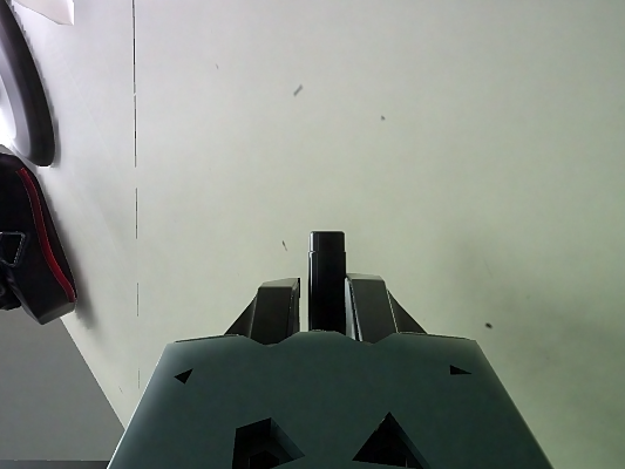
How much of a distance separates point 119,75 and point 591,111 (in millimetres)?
239

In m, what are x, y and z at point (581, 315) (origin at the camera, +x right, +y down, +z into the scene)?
(0.062, 0.019, 0.114)

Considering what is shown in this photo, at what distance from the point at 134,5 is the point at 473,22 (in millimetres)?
172

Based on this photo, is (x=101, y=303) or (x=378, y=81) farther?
(x=101, y=303)

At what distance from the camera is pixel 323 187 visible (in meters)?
0.168

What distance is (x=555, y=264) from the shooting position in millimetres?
114

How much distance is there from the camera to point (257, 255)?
0.222 m

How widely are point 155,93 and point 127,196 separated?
0.110m

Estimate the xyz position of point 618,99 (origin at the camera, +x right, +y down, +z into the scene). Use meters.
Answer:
(0.057, -0.025, 0.092)

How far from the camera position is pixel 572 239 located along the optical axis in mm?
108

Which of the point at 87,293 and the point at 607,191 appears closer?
the point at 607,191

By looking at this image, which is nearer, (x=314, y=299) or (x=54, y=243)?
(x=314, y=299)

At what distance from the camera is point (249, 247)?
0.225 metres

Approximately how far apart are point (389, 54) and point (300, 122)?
0.148 feet

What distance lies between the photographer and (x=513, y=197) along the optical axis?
0.379ft

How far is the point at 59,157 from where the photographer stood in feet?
1.406

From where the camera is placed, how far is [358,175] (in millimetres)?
153
